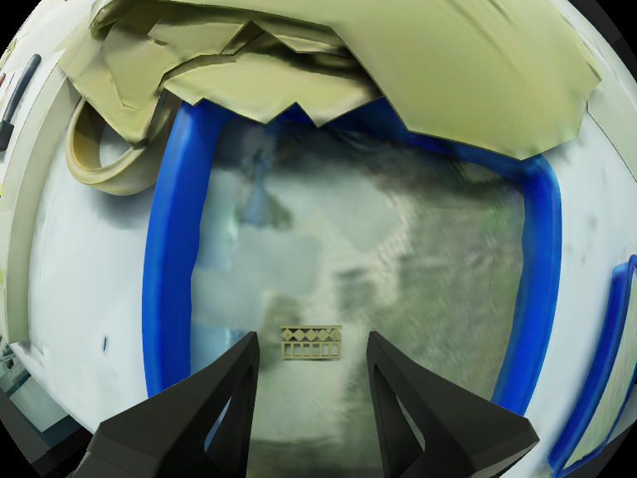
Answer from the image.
Q: Can you see whether the surface at (211, 373) or the surface at (242, 184) is farther from the camera?
A: surface at (242, 184)
Q: Can you see whether the surface at (420, 62) or the surface at (229, 323) is farther from the camera?
A: surface at (229, 323)
Q: Can you see whether the surface at (289, 148) or the surface at (387, 19) is farther from the camera?
A: surface at (289, 148)
Q: How far off is the blue tray at pixel (182, 197) from the small khaki lattice plate at pixel (301, 334)? (in m)
A: 0.081
Q: Where along the depth axis is the blue tray at pixel (182, 197), counting from the camera? (in m)
A: 0.099
